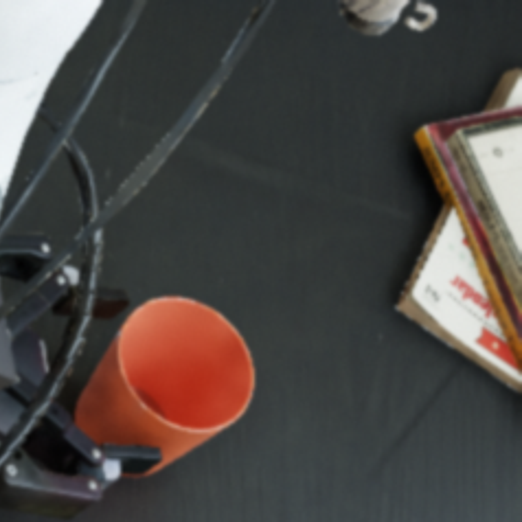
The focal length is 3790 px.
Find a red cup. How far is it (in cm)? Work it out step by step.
Position in the image: (154, 391)
Opposite edges: (109, 346), (227, 425)
Size in the image = √((227 - 109)² + (425 - 346)²) = 142 px
True size ≈ 7.4 cm
Distance = focal length · true size / size in the image = 3790 · 7.4 / 142 = 197.5 cm
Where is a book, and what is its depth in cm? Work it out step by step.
Position in the image: (452, 286)
Opposite edges: (419, 324), (486, 297)
Size in the image = √((486 - 419)² + (324 - 297)²) = 72 px
True size ≈ 4.3 cm
Distance = focal length · true size / size in the image = 3790 · 4.3 / 72 = 226.3 cm
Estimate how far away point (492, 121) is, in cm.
214.3
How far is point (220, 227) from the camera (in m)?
2.092
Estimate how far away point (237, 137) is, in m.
2.124
